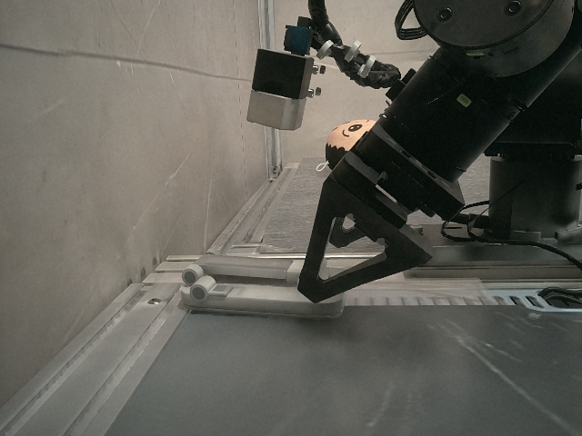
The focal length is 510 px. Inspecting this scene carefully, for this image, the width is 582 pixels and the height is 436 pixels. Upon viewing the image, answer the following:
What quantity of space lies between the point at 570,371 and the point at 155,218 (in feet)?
1.176

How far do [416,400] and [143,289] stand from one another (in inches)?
9.52

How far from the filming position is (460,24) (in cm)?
21.4

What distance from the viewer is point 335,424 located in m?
0.220

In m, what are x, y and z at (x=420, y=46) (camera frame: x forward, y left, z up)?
(1.126, -0.285, 0.378)

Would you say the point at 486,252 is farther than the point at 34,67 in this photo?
Yes

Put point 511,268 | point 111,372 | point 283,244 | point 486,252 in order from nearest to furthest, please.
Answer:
point 111,372, point 486,252, point 511,268, point 283,244

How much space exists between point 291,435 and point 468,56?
0.179 meters

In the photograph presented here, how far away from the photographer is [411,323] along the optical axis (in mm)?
311

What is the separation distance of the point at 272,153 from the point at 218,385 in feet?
3.146

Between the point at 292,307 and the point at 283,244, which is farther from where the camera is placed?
the point at 283,244

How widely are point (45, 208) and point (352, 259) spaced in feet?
0.826

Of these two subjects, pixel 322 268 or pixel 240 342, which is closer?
pixel 240 342

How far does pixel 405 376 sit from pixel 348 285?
0.199 feet

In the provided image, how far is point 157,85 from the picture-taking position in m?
0.499

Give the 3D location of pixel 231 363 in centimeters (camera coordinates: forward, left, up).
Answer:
(27.4, 3.2, -7.8)

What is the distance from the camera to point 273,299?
0.324 meters

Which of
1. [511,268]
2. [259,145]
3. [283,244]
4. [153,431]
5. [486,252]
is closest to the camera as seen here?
[153,431]

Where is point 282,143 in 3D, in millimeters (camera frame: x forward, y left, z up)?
(1196, 20, 176)

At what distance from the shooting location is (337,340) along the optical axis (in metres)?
0.295

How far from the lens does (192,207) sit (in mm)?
601

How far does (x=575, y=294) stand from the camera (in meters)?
0.357

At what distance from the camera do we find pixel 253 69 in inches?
40.37
